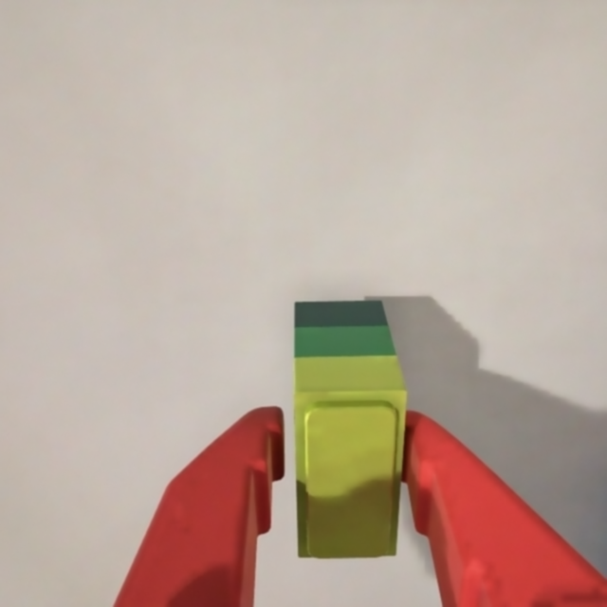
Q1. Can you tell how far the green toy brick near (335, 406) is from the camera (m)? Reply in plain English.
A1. 0.09 meters, roughly.

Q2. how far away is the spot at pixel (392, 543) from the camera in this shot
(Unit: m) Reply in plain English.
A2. Roughly 0.10 meters.

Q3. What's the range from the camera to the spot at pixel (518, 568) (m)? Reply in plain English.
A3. I'd say 0.07 meters.

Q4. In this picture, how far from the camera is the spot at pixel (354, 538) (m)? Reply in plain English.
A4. About 0.10 meters.

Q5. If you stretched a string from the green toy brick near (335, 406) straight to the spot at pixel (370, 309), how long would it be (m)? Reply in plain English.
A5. 0.03 meters or so.

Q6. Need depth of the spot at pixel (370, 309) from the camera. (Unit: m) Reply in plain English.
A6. 0.11 meters, roughly.

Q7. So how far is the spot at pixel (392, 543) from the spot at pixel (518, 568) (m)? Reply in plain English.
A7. That's roughly 0.03 meters.

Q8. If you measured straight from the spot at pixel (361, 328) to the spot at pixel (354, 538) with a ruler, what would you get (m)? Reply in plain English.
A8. It comes to 0.03 meters.

